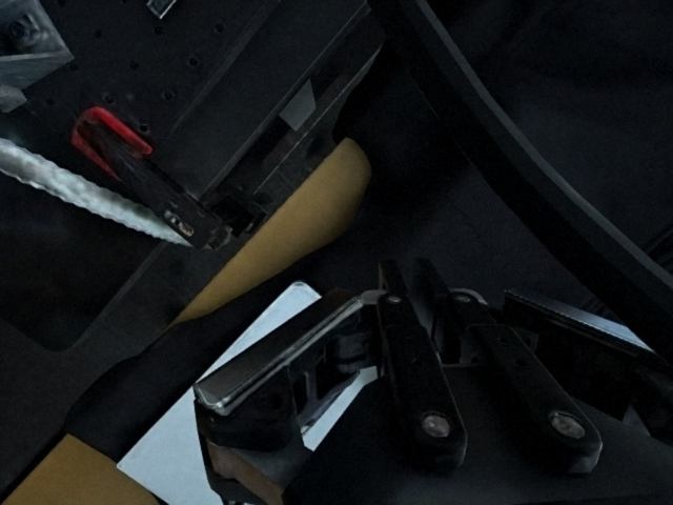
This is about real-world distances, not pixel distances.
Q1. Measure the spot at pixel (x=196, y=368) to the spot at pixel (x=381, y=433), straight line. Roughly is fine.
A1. About 22 cm.

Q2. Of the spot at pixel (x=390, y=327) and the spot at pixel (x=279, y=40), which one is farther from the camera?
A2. The spot at pixel (x=279, y=40).

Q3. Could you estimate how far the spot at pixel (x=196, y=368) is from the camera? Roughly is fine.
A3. About 26 cm.

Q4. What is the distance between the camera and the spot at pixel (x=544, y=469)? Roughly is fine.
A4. About 7 cm.

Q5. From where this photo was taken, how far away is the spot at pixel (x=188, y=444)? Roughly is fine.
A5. About 27 cm.

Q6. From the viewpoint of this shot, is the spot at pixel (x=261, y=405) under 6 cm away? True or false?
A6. False.

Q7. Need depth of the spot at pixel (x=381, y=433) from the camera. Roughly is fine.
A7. About 8 cm.

